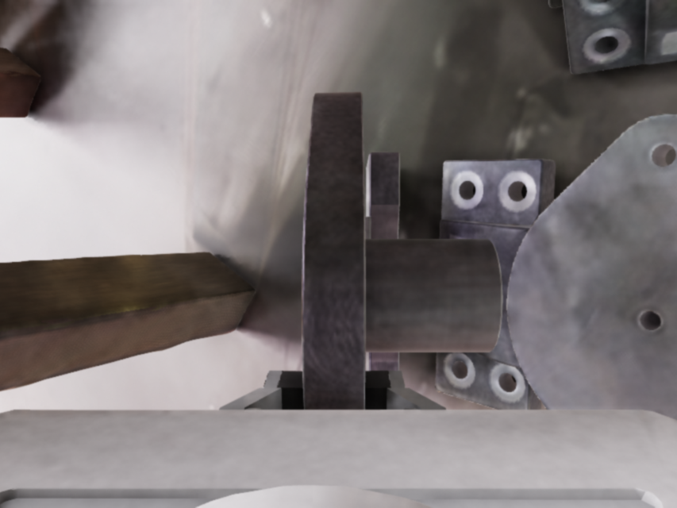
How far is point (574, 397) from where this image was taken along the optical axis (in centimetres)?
27.4

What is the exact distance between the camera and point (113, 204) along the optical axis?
0.493m

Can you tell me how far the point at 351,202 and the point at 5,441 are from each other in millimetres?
119

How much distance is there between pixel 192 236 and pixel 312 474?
350mm

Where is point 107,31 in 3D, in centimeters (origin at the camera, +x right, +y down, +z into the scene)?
(-19.0, -18.3, 47.7)

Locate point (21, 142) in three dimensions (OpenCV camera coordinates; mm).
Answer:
(-292, -103, 536)

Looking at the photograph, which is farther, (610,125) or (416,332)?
(610,125)

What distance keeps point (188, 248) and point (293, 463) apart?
347mm

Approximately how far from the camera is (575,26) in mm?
289

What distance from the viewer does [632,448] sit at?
0.141 m

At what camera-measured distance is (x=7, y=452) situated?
14.2 centimetres

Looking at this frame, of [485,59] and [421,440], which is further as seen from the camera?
[485,59]

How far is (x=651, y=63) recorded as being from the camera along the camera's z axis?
0.970 feet

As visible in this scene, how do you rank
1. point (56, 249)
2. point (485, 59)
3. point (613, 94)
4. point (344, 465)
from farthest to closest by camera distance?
1. point (56, 249)
2. point (485, 59)
3. point (613, 94)
4. point (344, 465)

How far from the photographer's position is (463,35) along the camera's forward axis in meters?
0.350

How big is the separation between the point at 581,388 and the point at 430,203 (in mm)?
149

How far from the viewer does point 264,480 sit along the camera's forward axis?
13.0 centimetres
